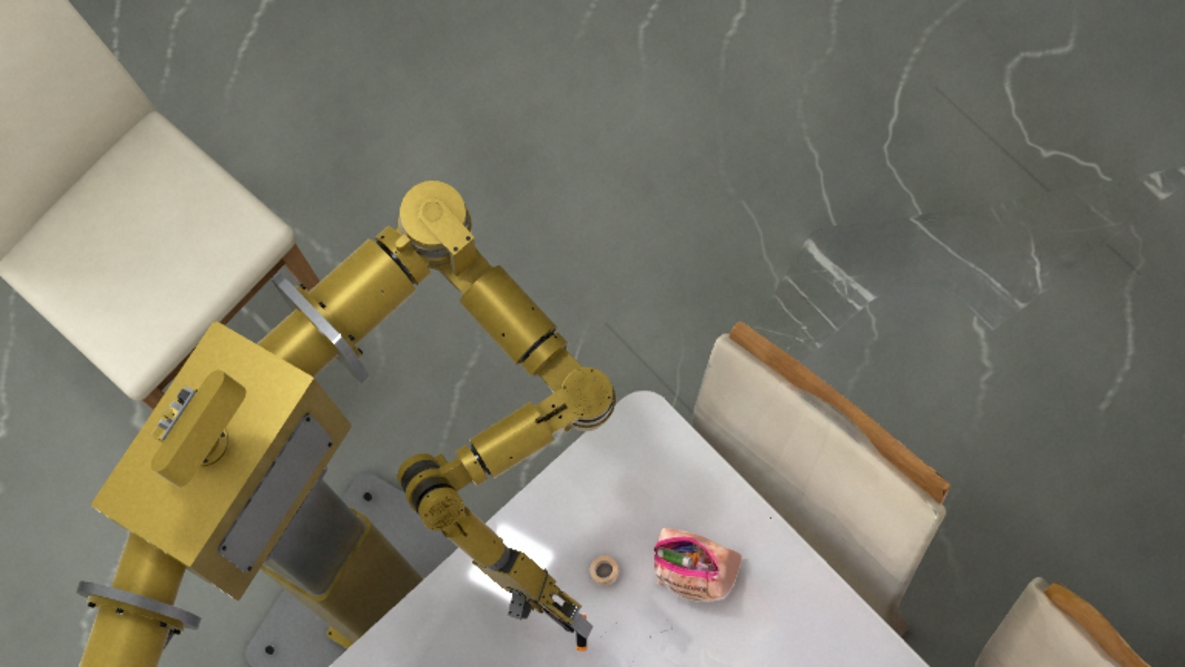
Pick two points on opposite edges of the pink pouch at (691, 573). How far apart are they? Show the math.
True size: about 9.7 cm
Edge pixels: (684, 597), (704, 537)
Apparent size = sqrt((704 - 684)^2 + (597 - 537)^2) = 63 px
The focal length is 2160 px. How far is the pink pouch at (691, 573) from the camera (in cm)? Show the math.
Distance from the camera = focal length * true size / apparent size = 2160 * 9.7 / 63 = 332.6 cm
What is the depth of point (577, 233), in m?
4.460
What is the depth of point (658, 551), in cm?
336.0
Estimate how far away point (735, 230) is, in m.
4.425
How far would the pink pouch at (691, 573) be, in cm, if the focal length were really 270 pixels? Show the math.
Distance from the camera = focal length * true size / apparent size = 270 * 9.7 / 63 = 41.6 cm
